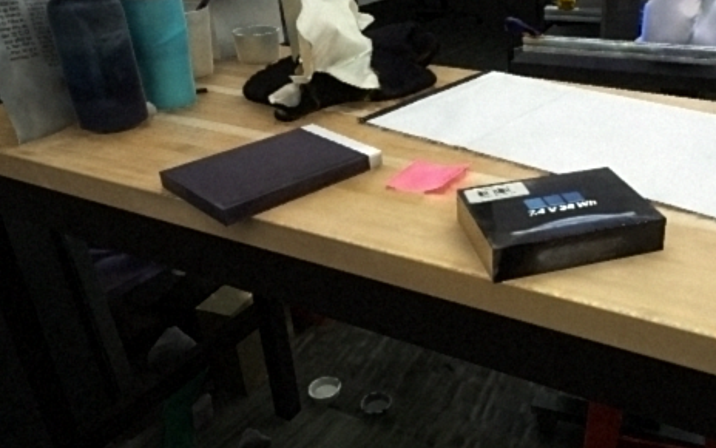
The Euclidean distance from the dark purple flat box at (330, 161) to the crumpled cream cloth at (343, 48) measures 294 mm.
The surface at (261, 230) appears at a camera distance of 796 mm.
For the dark purple flat box at (330, 161) versus the surface at (462, 380), the deeper object is the surface at (462, 380).
The estimated depth of the crumpled cream cloth at (343, 48) from the camera is 1081 mm.
